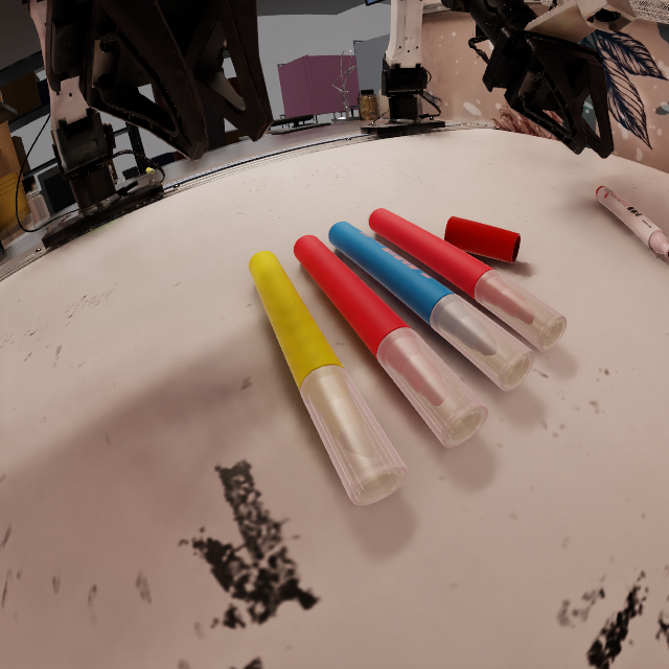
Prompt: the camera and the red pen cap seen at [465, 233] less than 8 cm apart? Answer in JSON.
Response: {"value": false}

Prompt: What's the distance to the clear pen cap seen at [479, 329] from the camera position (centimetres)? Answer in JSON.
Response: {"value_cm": 9.9}

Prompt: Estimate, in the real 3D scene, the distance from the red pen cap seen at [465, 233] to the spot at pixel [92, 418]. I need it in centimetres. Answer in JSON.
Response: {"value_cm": 18.9}

